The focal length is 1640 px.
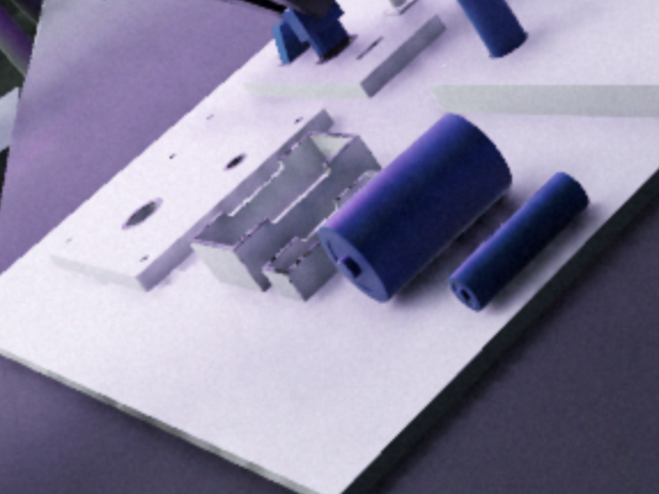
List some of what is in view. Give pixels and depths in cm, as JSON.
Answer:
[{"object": "thin blue rod", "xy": [471, 274], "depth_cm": 48.5}, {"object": "large blue cylinder", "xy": [386, 247], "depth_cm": 51.6}]

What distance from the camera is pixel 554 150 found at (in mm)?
551

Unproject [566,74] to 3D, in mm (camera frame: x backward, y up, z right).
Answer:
(-560, 59, 81)

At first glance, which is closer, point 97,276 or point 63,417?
point 63,417

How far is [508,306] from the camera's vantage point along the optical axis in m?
0.483

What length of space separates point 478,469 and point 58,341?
287 mm

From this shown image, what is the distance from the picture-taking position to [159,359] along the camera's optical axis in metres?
0.603

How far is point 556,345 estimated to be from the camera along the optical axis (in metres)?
0.463

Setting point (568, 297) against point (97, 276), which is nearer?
point (568, 297)

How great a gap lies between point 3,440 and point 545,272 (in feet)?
0.846

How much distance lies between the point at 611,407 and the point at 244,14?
1.907 ft

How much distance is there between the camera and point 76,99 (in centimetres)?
103.1

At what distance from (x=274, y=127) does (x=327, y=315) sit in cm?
18.0

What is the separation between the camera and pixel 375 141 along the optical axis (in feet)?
2.147

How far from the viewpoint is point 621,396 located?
1.394ft

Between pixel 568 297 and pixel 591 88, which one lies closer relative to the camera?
pixel 568 297

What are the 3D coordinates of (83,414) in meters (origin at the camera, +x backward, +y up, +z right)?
(-0.620, -0.063, -0.092)

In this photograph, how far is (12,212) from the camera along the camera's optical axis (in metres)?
0.905
